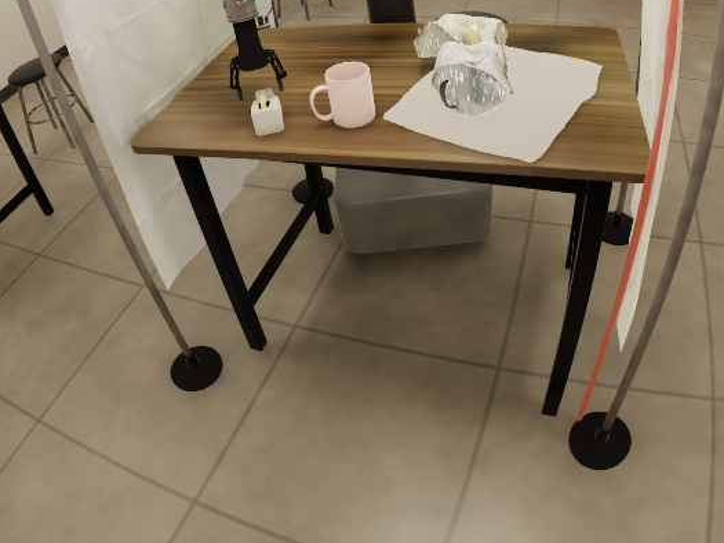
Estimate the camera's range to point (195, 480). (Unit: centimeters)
134 cm.

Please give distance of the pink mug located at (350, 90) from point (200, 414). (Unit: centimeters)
98 cm.

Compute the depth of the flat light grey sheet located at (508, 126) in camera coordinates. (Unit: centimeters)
94 cm.

